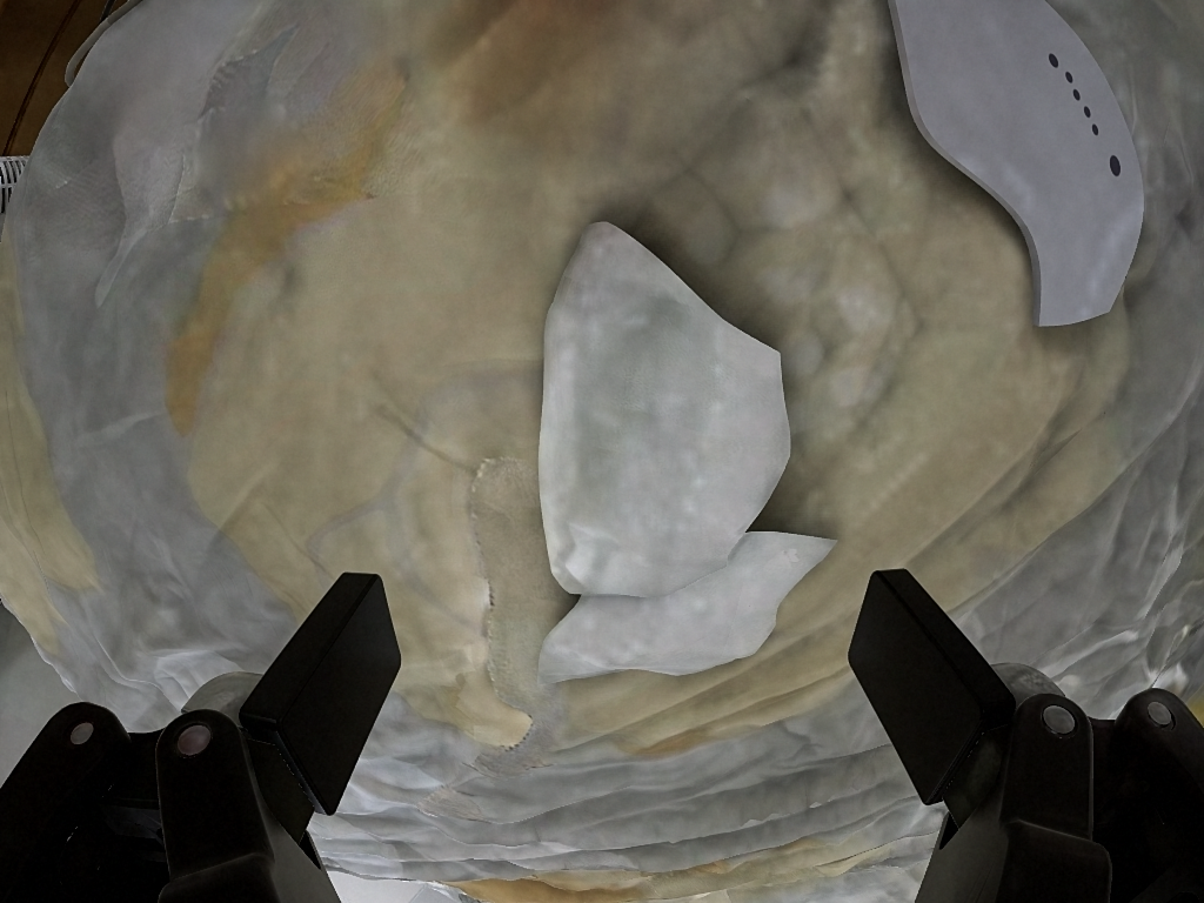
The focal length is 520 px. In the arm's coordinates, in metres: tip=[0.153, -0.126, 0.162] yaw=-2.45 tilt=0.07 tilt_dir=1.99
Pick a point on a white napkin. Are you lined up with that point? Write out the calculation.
White napkin: pixel (647, 510)
Spot straight below the gripper: (621, 452)
Offset right in the image ≈ 0.009 m
Offset up in the image ≈ -0.016 m
Image right, in the arm's axes = (cos(yaw), sin(yaw)) = (cos(-2.45), sin(-2.45)) = (-0.770, -0.638)
Image up, in the arm's axes = (-sin(yaw), cos(yaw)) = (0.638, -0.770)
Move = offset right × image right + offset up × image up = 0.009 × (-0.770, -0.638) + (-0.016) × (0.638, -0.770) = (-0.017, 0.007) m
New position = tip + move = (0.153, -0.126) + (-0.017, 0.007) = (0.136, -0.119) m
Length of the move = √((-0.017)² + 0.007²) = 0.018 m
Lined up (within 0.02 m)? 0.018 < 0.02, so yes
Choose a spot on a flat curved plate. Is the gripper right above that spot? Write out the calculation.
Flat curved plate: pixel (1085, 186)
Spot straight below the gripper: (621, 452)
Offset right in the image ≈ 0.187 m
Offset up in the image ≈ 0.110 m
Image right, in the arm's axes = (cos(yaw), sin(yaw)) = (cos(-2.45), sin(-2.45)) = (-0.770, -0.638)
Image up, in the arm's axes = (-sin(yaw), cos(yaw)) = (0.638, -0.770)
Move = offset right × image right + offset up × image up = 0.187 × (-0.770, -0.638) + 0.110 × (0.638, -0.770) = (-0.074, -0.204) m
New position = tip + move = (0.153, -0.126) + (-0.074, -0.204) = (0.079, -0.330) m
Length of the move = √((-0.074)² + (-0.204)²) = 0.217 m
Lined up (within 0.02 m)? 0.217 ≥ 0.02, so no
